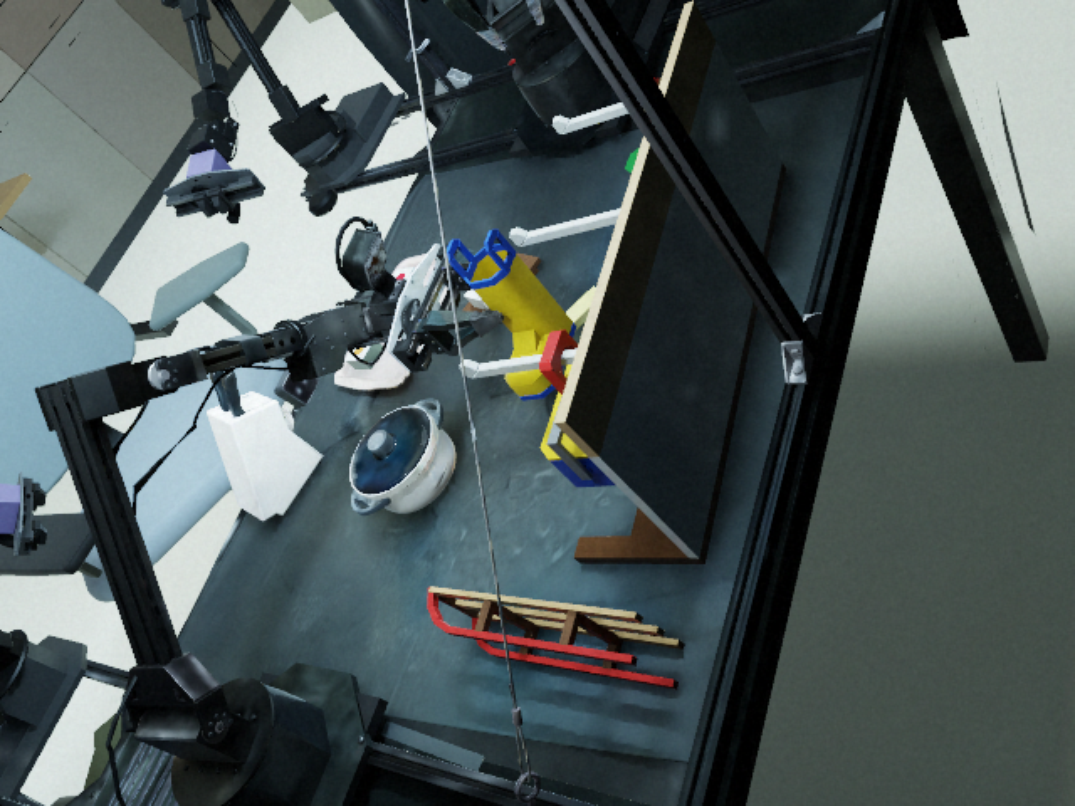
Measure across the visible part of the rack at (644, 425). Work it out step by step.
Physical size ≈ 30.0 cm
Edges: (620, 208), (692, 563)
Size in the image = √((692 − 620)² + (563 − 208)²) = 362 px
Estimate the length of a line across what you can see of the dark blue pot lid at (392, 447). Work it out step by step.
Physical size ≈ 11.1 cm
Edges: (354, 486), (426, 414)
Size in the image = √((426 − 354)² + (486 − 414)²) = 102 px
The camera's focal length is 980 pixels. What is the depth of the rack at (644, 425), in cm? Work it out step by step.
Depth = focal length × physical size ÷ size in the image = 980 × 30.0 ÷ 362 = 81.2 cm
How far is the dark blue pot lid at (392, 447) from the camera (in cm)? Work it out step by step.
Depth = focal length × physical size ÷ size in the image = 980 × 11.1 ÷ 102 = 106.6 cm
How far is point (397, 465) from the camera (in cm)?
104.4
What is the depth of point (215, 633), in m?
1.17
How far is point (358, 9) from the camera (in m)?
1.66
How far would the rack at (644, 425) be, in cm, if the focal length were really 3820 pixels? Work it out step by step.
Depth = focal length × physical size ÷ size in the image = 3820 × 30.0 ÷ 362 = 316.6 cm
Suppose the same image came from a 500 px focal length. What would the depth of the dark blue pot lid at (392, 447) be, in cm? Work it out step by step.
Depth = focal length × physical size ÷ size in the image = 500 × 11.1 ÷ 102 = 54.4 cm
